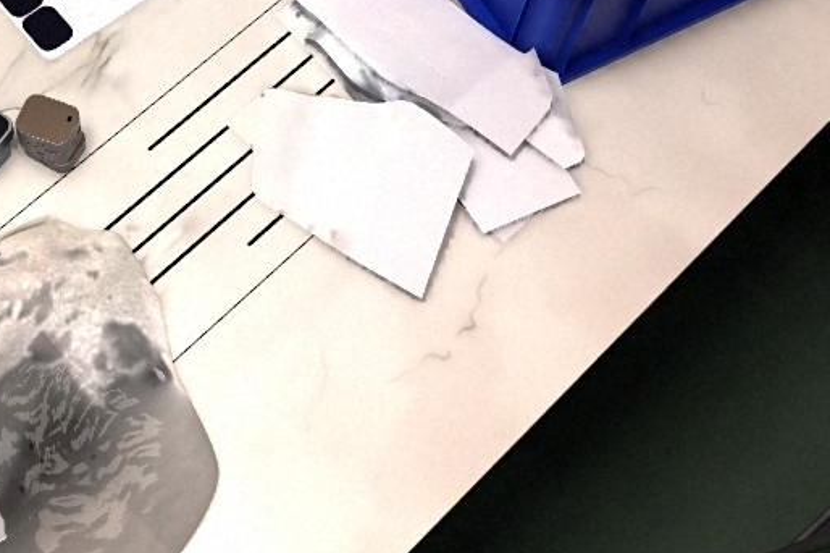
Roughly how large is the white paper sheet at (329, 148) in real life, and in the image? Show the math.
Real size ≈ 24.2 cm
Edges: (252, 102), (448, 220)
Size in the image = √((448 − 252)² + (220 − 102)²) = 229 px
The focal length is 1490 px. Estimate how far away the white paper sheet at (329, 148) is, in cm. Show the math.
Depth = focal length × real size / size in the image = 1490 × 24.2 / 229 = 157.5 cm
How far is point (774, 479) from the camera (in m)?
2.126
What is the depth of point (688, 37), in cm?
160.4
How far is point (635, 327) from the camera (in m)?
2.231
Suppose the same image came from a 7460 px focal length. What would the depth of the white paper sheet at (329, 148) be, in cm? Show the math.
Depth = focal length × real size / size in the image = 7460 × 24.2 / 229 = 788.3 cm
